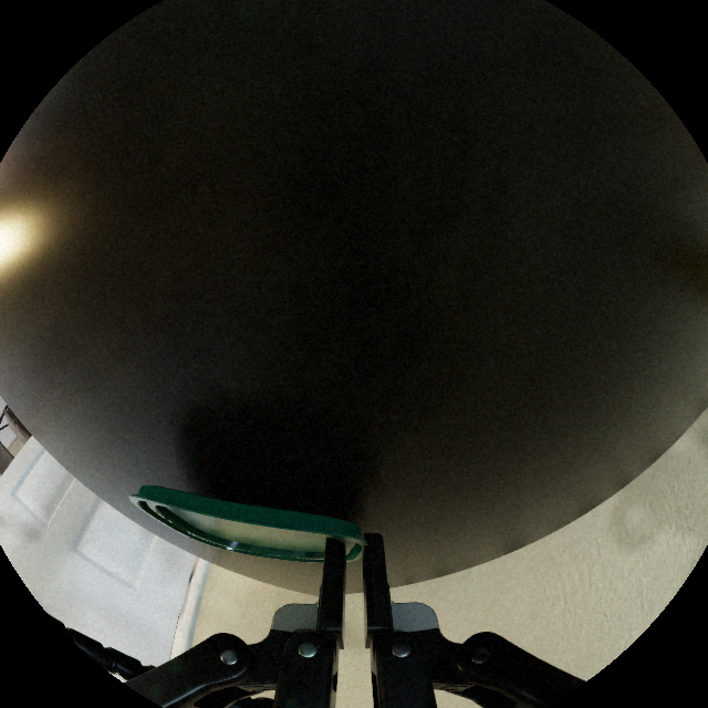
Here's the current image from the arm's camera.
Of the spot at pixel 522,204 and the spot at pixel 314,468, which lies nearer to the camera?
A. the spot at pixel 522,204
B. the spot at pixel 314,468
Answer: A
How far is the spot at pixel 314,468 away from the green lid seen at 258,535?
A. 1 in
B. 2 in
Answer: B
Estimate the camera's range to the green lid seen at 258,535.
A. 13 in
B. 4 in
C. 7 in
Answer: B
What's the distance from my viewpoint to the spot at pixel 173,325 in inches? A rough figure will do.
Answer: 2 in.
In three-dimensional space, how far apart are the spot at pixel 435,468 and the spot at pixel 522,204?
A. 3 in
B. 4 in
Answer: A
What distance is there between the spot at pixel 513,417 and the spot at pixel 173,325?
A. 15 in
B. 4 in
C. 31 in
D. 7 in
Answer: B
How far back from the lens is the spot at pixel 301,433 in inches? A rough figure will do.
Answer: 3 in.
